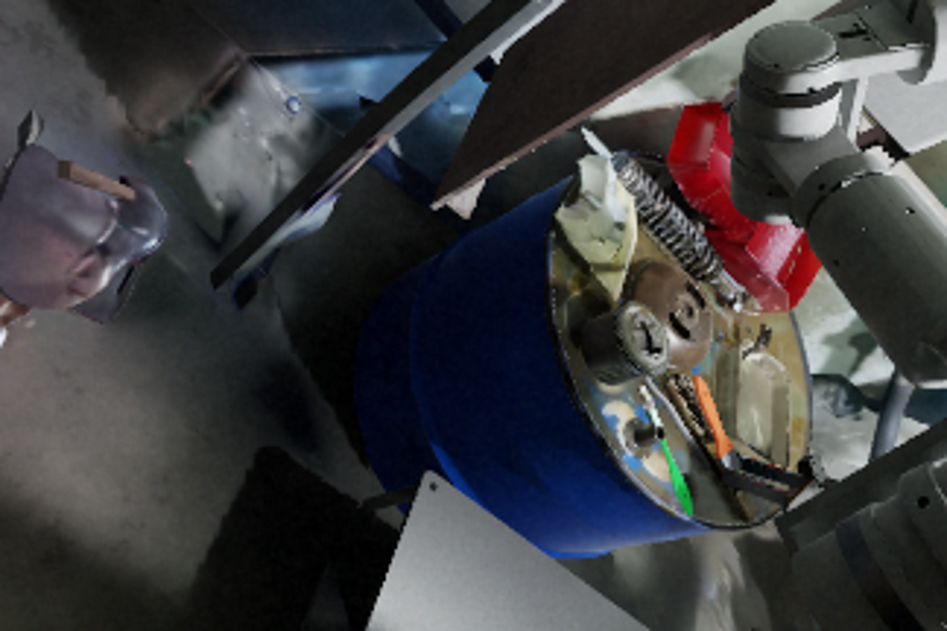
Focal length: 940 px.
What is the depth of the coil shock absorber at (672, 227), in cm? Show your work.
Actual size ≈ 39.1 cm
Edges: (582, 128), (751, 315)
Size in the image = √((751 − 582)² + (315 − 128)²) = 252 px
Depth = focal length × actual size ÷ size in the image = 940 × 39.1 ÷ 252 = 145.8 cm
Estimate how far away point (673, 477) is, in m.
1.246
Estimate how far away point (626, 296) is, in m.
1.325
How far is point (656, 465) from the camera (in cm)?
124.2
